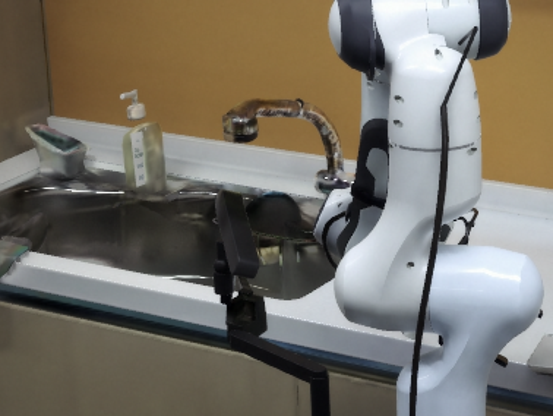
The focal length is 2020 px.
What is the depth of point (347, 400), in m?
3.198
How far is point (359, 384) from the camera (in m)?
3.176
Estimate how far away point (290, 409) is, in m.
3.267
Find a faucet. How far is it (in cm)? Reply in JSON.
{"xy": [242, 117], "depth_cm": 344.6}
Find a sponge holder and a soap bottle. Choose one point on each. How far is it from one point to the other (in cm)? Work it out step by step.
Sponge holder: pixel (51, 163), depth ≈ 398.1 cm
Soap bottle: pixel (139, 147), depth ≈ 382.8 cm
Difference in the image plane ≈ 18.9 cm
Depth difference = 398.1 - 382.8 = 15.3 cm
Total distance = √(difference in the image plane² + depth difference²) = √(18.9² + 15.3²) = 24.3 cm
